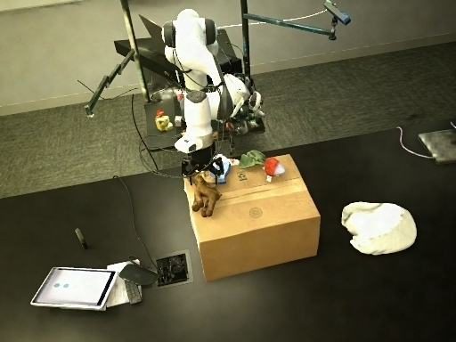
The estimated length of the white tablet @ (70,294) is 0.28m.
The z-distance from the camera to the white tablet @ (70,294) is 1.60m.
